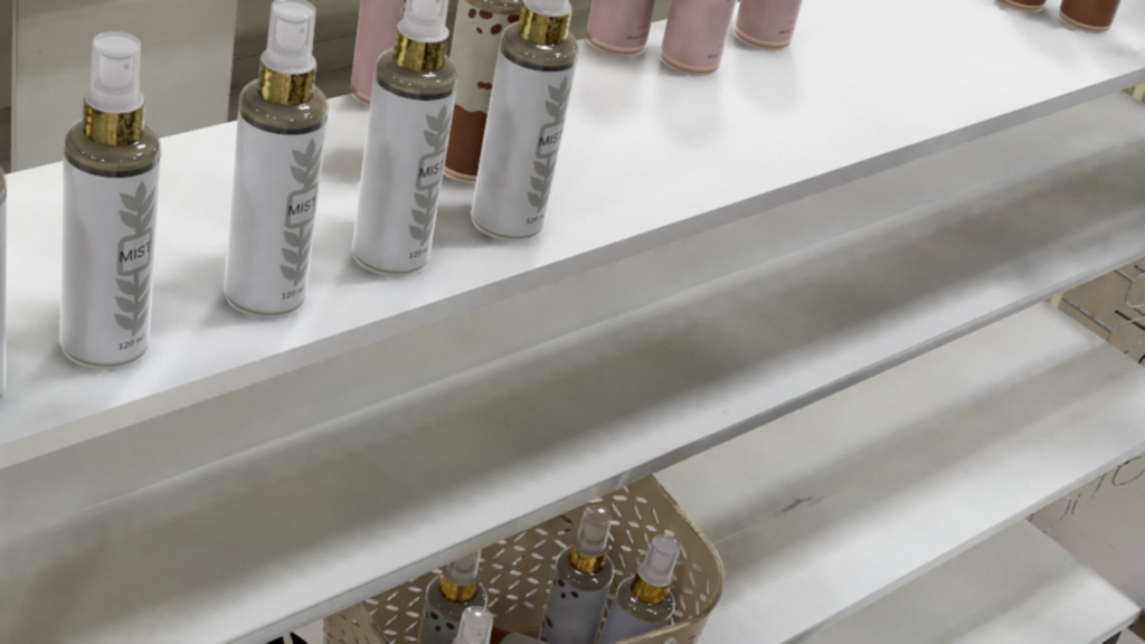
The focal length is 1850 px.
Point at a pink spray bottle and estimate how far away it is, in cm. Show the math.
Position in the image: (709, 20)
Edge pixels: (665, 26), (726, 40)
Apparent span = √((726 - 665)² + (40 - 26)²) = 63 px
True span ≈ 4.1 cm
Depth = focal length × true span / apparent span = 1850 × 4.1 / 63 = 120.4 cm
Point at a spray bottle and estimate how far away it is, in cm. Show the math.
Position in the image: (574, 616)
Edge pixels: (550, 585), (606, 598)
Apparent span = √((606 - 550)² + (598 - 585)²) = 57 px
True span ≈ 4.2 cm
Depth = focal length × true span / apparent span = 1850 × 4.2 / 57 = 136.3 cm
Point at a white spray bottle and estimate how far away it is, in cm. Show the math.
Position in the image: (103, 271)
Edge pixels: (61, 227), (156, 230)
Apparent span = √((156 - 61)² + (230 - 227)²) = 95 px
True span ≈ 4.2 cm
Depth = focal length × true span / apparent span = 1850 × 4.2 / 95 = 81.8 cm
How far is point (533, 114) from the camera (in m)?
0.979
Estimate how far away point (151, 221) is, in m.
0.841
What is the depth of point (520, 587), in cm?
139.2
